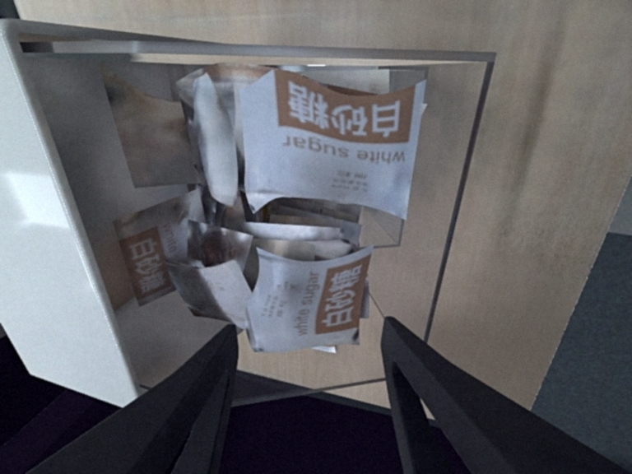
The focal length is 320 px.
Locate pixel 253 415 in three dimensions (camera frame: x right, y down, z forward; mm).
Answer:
(-274, 788, 1396)

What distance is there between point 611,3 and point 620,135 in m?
0.090

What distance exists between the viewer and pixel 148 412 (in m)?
0.062

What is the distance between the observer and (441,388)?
0.067 m

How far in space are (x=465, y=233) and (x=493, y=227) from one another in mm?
24

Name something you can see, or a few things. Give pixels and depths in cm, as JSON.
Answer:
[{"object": "sugar sachet", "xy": [216, 131], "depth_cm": 11.8}]

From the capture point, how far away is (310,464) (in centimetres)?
121.4

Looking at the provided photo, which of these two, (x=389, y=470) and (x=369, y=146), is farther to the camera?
(x=389, y=470)

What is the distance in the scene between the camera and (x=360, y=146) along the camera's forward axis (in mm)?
108

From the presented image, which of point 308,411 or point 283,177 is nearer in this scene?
point 283,177

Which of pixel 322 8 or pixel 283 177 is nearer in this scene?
pixel 283 177

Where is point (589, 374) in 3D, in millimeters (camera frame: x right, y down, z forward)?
(968, 488, 1122)

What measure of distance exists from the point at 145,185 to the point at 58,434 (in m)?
1.681

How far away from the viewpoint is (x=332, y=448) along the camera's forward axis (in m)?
1.268

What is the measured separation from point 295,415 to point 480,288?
1327 millimetres

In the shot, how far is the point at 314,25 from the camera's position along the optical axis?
26.8 cm

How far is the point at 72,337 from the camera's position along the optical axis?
0.386ft

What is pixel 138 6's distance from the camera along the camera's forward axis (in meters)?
0.305
